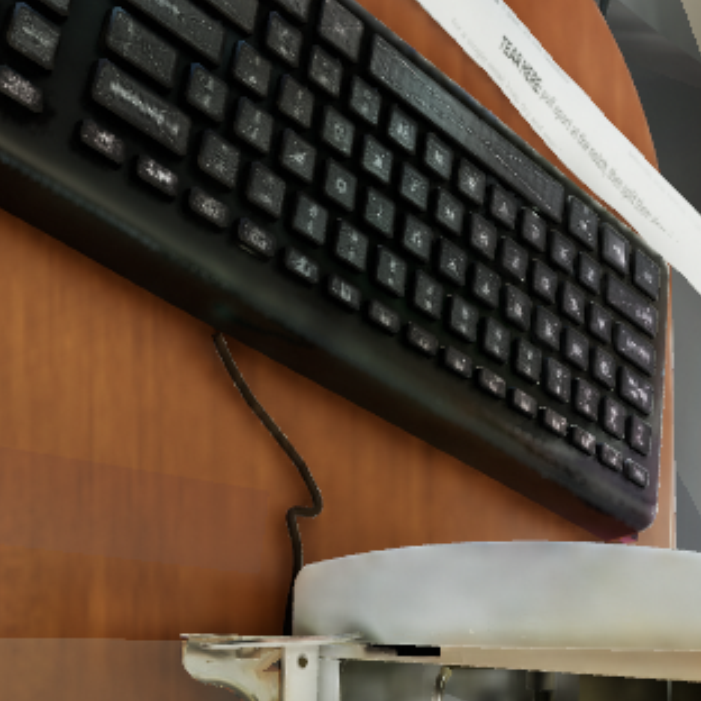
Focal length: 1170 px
Query: Is it point [648, 625] or the black cable located at [225, 351] that's farther from the camera?
a: the black cable located at [225, 351]
b: point [648, 625]
Result: a: the black cable located at [225, 351]
Query: Is it point [194, 275] or the white paper strip located at [506, 52] that's farther from the camera?
a: the white paper strip located at [506, 52]
b: point [194, 275]
Result: a: the white paper strip located at [506, 52]
Query: Is it point [589, 219] or point [520, 601] that's farther from the camera?
a: point [589, 219]
b: point [520, 601]
Result: a: point [589, 219]
Query: Is it point [180, 142] or point [497, 331] that's farther from the camera?
a: point [497, 331]
b: point [180, 142]
Result: a: point [497, 331]
Query: How far away from the viewer does point [295, 10] sit?
a: 147.3 cm
b: 41.9 cm
c: 78.6 cm
d: 22.4 cm
Result: b: 41.9 cm
